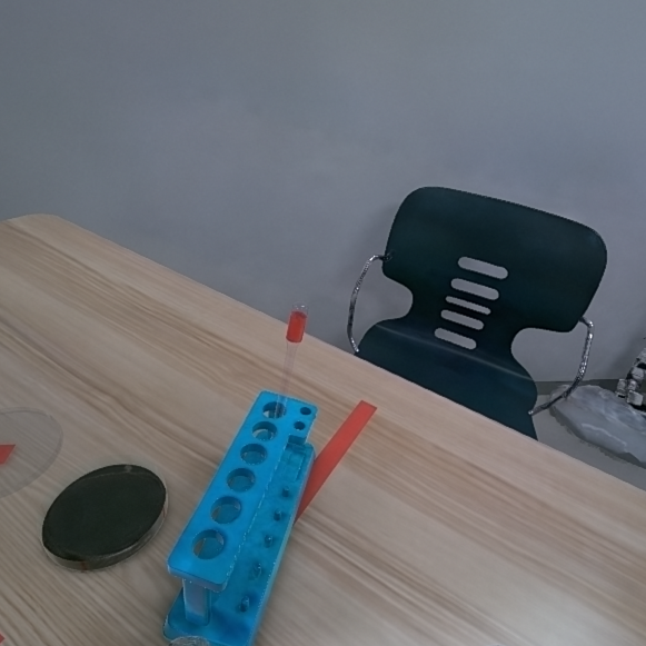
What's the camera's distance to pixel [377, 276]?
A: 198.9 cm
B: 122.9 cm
B
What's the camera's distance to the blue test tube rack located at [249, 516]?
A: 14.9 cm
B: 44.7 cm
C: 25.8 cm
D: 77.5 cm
C
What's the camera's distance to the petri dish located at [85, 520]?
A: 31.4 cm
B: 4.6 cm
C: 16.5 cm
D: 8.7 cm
A
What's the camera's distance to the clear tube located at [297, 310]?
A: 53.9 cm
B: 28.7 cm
B
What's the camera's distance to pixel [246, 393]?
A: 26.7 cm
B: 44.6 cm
B
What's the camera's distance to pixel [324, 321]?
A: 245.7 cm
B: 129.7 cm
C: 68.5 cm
B
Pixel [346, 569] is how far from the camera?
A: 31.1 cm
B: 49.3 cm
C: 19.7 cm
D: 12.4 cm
A
